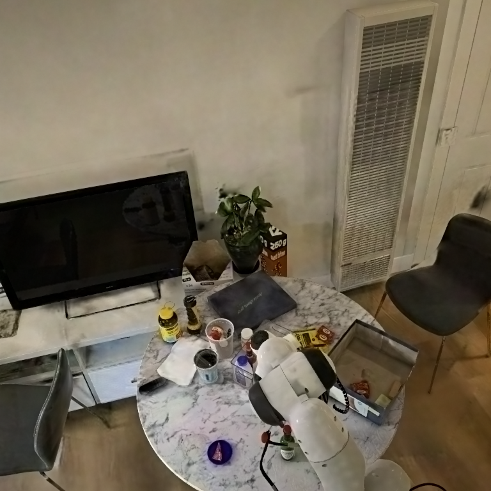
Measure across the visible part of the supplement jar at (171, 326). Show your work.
True size ≈ 8.1 cm
Endpoints: (160, 330), (179, 325)
Apparent size = √((179 − 160)² + (330 − 325)²) = 20 px
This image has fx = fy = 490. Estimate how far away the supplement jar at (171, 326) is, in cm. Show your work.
Distance = focal length × true size / apparent size = 490 × 8.1 / 20 = 198.4 cm
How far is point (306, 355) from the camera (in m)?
1.153
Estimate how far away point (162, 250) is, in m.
2.447
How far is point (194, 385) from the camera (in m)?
1.934
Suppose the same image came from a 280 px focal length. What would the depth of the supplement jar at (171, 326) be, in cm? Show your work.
Distance = focal length × true size / apparent size = 280 × 8.1 / 20 = 113.4 cm
